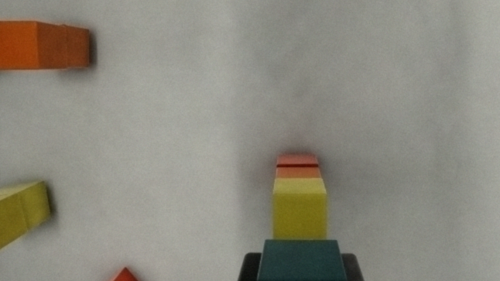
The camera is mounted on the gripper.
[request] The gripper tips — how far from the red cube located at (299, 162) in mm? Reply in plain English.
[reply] roughly 107mm
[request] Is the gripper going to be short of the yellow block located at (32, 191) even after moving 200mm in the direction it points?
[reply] No.
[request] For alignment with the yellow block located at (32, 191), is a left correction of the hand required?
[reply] Yes.
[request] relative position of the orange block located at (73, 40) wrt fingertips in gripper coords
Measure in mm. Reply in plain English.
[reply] The fingertips need to go 138mm left, 88mm up and 107mm forward.
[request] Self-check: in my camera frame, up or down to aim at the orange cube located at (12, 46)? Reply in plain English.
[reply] Up, as the camera sees it.
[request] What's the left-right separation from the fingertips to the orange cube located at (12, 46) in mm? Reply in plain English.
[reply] Something like 150mm left.
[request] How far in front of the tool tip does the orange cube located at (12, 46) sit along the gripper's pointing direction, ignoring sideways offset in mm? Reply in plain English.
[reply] 74mm more.
